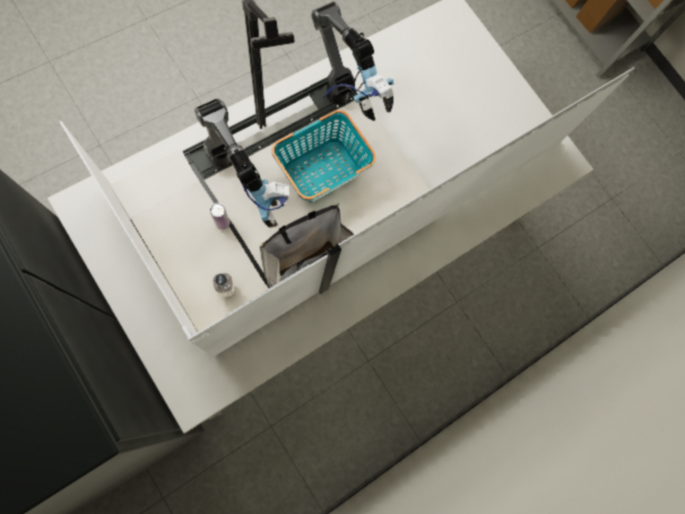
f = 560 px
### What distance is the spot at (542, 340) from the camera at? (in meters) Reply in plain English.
I'd say 3.09 metres.

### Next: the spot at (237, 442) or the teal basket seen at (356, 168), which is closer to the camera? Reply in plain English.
The teal basket seen at (356, 168), I think.

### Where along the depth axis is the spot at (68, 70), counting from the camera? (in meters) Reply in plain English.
Around 3.25 metres.

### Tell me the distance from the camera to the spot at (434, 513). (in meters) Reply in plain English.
Roughly 1.74 metres from the viewpoint.

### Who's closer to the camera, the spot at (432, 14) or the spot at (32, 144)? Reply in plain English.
the spot at (432, 14)

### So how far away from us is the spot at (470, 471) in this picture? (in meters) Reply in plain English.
Depth: 1.91 metres.

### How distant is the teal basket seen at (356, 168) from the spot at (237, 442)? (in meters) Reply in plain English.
They're about 1.50 metres apart.

